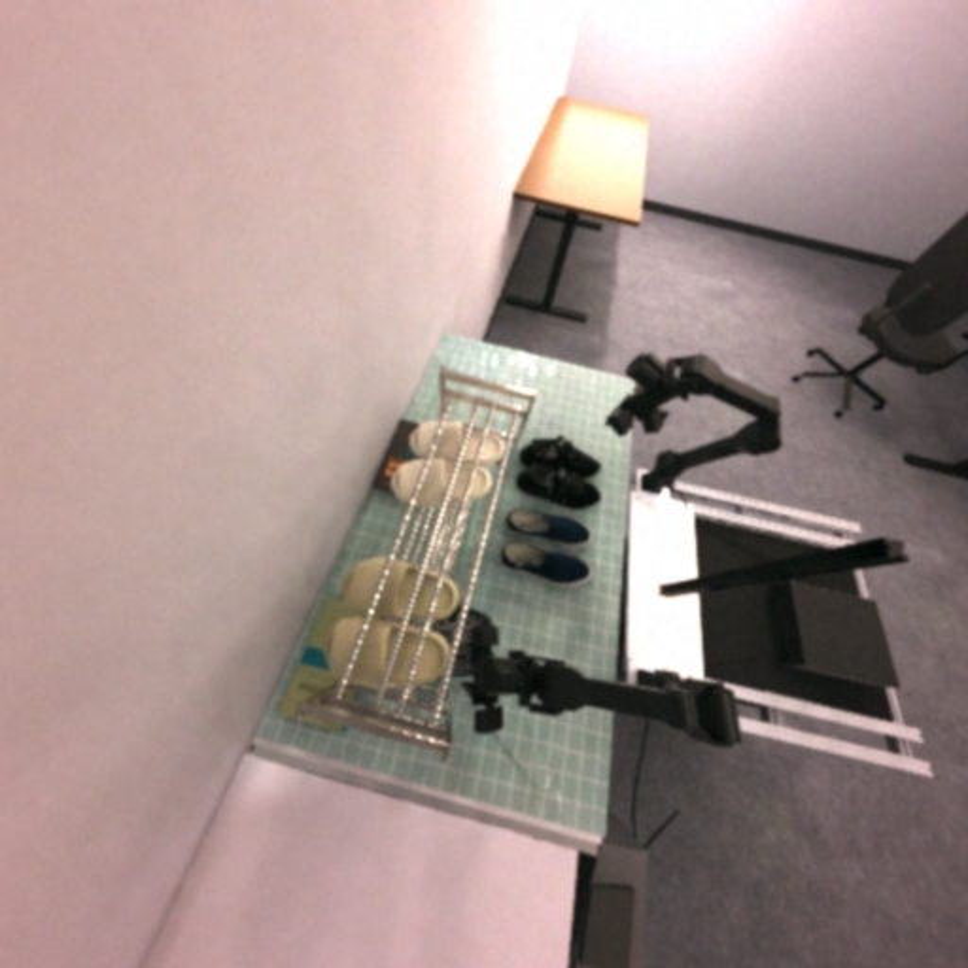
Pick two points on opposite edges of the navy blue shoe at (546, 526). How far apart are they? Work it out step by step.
Physical size: about 26.6 cm
Endpoints: (504, 516), (591, 538)
Size in pixels = sqrt((591 - 504)^2 + (538 - 516)^2) = 90 px
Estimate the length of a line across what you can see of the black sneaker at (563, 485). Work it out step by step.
Physical size: about 26.8 cm
Endpoints: (522, 471), (601, 499)
Size in pixels = sqrt((601 - 522)^2 + (499 - 471)^2) = 84 px
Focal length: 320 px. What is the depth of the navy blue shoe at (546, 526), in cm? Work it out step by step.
Distance = focal length * physical size / size in pixels = 320 * 26.6 / 90 = 94.6 cm
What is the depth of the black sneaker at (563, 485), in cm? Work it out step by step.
Distance = focal length * physical size / size in pixels = 320 * 26.8 / 84 = 102.1 cm
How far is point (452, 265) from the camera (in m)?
1.177
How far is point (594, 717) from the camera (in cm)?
81.0
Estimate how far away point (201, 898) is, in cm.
63.2
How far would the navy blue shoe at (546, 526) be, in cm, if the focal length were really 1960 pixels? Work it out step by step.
Distance = focal length * physical size / size in pixels = 1960 * 26.6 / 90 = 579.3 cm
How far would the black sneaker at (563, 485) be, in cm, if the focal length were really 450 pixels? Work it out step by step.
Distance = focal length * physical size / size in pixels = 450 * 26.8 / 84 = 143.6 cm
